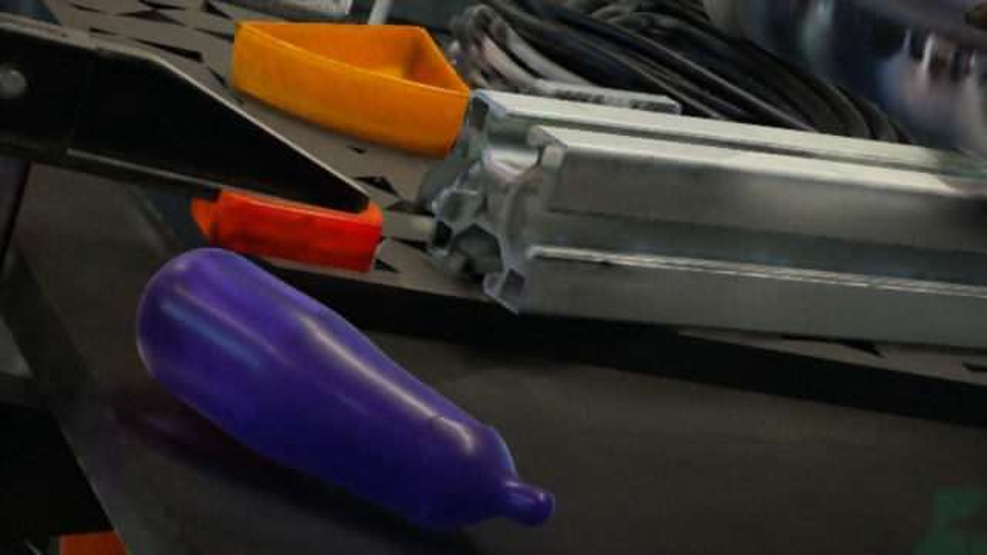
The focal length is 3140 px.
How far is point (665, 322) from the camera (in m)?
0.70
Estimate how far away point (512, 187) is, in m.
0.68
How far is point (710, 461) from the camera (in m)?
0.65
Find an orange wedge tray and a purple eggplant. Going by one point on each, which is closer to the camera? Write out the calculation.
Orange wedge tray: at (360, 62), depth ≈ 84.4 cm
Purple eggplant: at (205, 349), depth ≈ 56.2 cm
Comparison: 56.2 < 84.4
Closer to the camera: purple eggplant
